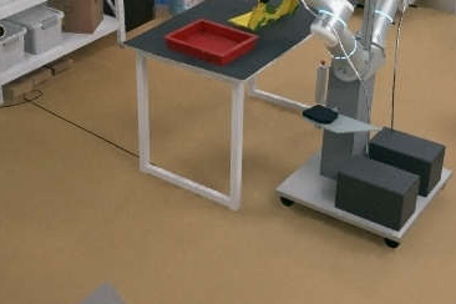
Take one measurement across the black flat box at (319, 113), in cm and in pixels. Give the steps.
Real size ≈ 13.8 cm
Edge pixels: (307, 108), (335, 120)
Apparent size = √((335 - 307)² + (120 - 108)²) = 30 px
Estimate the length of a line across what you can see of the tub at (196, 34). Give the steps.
Real size ≈ 35.9 cm
Edge pixels: (175, 31), (245, 52)
Apparent size = √((245 - 175)² + (52 - 31)²) = 73 px
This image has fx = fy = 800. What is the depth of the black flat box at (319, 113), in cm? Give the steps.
Depth = focal length × real size / apparent size = 800 × 13.8 / 30 = 368.0 cm
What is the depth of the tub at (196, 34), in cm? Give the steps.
Depth = focal length × real size / apparent size = 800 × 35.9 / 73 = 393.4 cm
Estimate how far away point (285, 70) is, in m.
5.274
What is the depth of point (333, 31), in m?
3.276
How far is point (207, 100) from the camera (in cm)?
490.2
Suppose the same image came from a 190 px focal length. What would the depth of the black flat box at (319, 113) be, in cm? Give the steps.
Depth = focal length × real size / apparent size = 190 × 13.8 / 30 = 87.4 cm
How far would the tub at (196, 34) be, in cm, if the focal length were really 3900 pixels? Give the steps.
Depth = focal length × real size / apparent size = 3900 × 35.9 / 73 = 1917.9 cm
